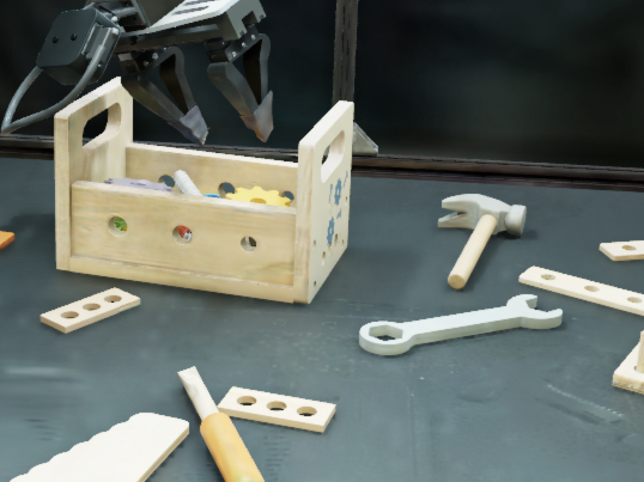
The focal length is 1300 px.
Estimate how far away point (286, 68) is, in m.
1.272
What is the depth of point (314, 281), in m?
0.997
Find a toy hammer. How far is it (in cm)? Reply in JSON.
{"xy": [480, 207], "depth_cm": 113.8}
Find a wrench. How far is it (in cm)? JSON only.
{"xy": [526, 303], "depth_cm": 99.2}
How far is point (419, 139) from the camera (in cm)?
129.7
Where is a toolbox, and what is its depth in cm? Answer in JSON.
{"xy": [277, 274], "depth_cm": 98.9}
